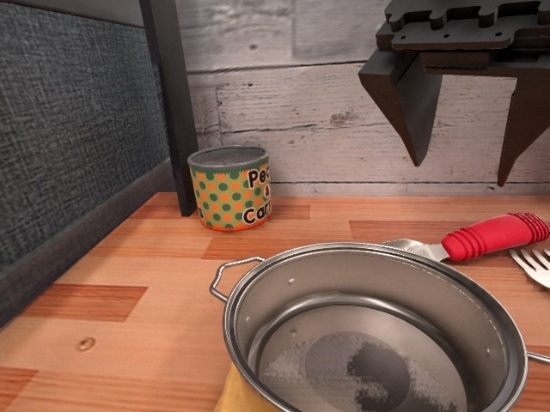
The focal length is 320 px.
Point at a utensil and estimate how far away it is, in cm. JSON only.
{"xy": [464, 247], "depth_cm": 20.3}
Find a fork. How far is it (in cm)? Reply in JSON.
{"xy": [539, 278], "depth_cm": 18.8}
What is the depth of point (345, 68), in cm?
27.6
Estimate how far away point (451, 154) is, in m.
0.29
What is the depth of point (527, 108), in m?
0.14
